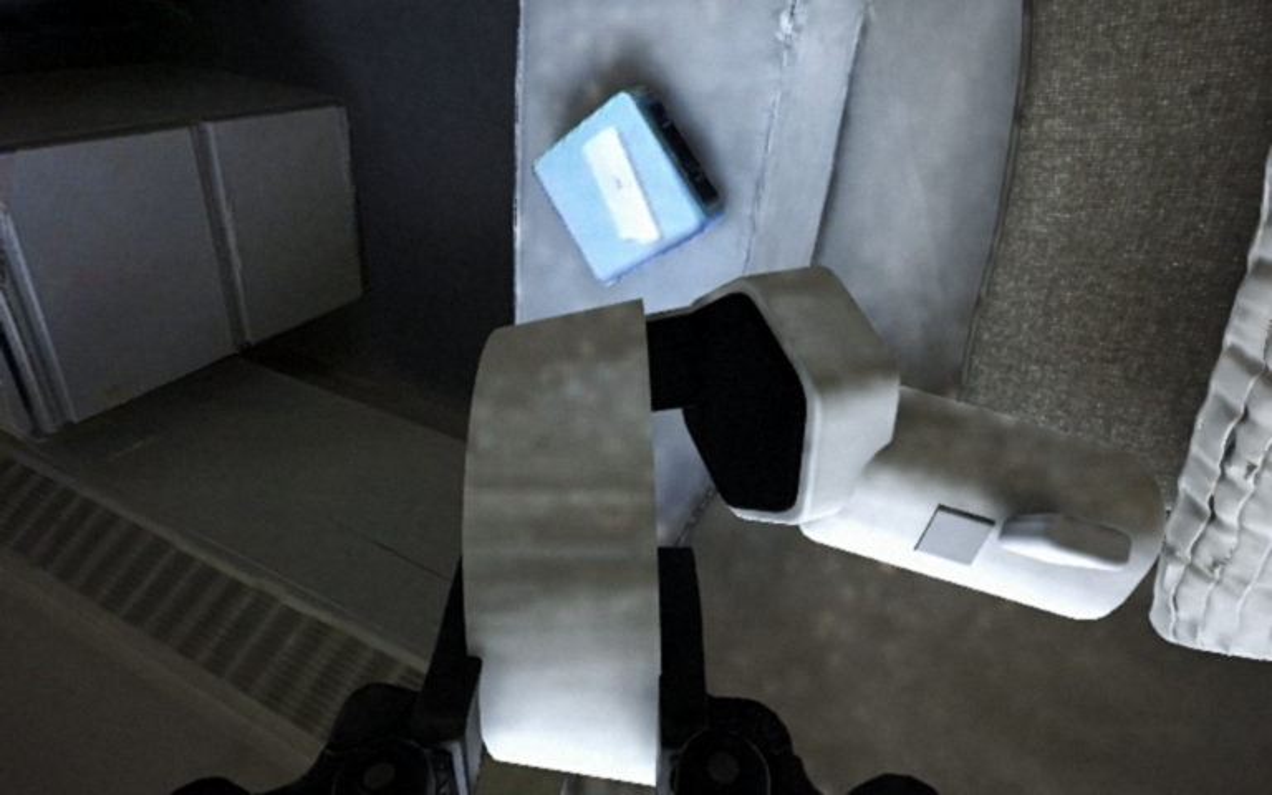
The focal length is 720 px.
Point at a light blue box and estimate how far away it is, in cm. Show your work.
Location: (615, 207)
Opposite edges: (586, 119), (666, 253)
Apparent size = √((666 - 586)² + (253 - 119)²) = 156 px
Real size ≈ 12.1 cm
Depth = focal length × real size / apparent size = 720 × 12.1 / 156 = 55.8 cm
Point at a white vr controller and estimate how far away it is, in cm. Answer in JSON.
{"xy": [974, 515], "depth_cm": 12.6}
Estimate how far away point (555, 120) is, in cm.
62.3
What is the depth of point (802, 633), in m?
0.58
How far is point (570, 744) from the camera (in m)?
0.11
